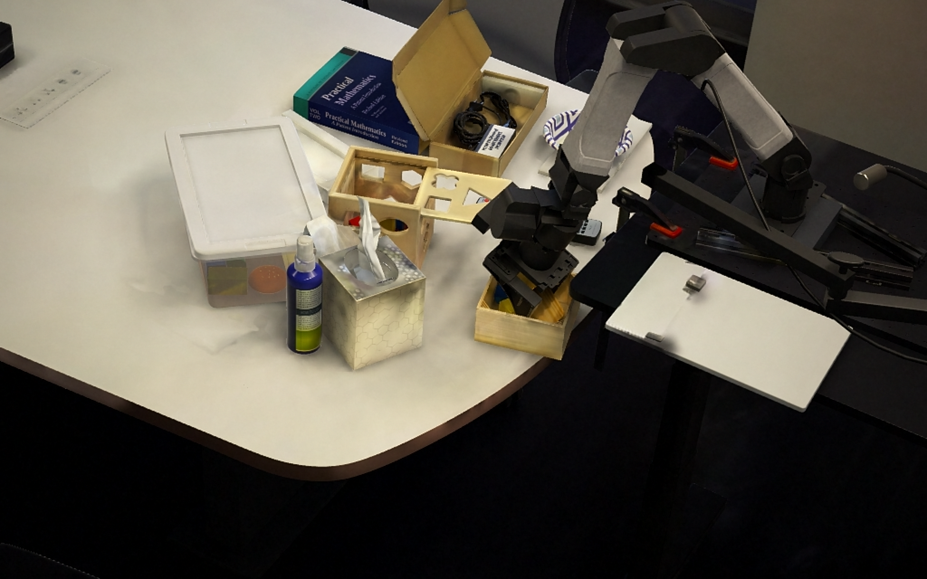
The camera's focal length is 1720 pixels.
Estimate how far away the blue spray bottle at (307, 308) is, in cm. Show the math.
Actual size ≈ 4.9 cm
Endpoints: (287, 308), (322, 308)
Size in the image = 322 - 287 = 35 px
Depth = focal length × actual size / size in the image = 1720 × 4.9 / 35 = 240.8 cm
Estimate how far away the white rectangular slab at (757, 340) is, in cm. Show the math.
Actual size ≈ 29.2 cm
Endpoints: (633, 287), (829, 371)
Size in the image = √((829 - 633)² + (371 - 287)²) = 213 px
Depth = focal length × actual size / size in the image = 1720 × 29.2 / 213 = 235.8 cm
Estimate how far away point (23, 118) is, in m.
2.897
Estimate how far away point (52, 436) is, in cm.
337.5
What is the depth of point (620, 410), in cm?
354.1
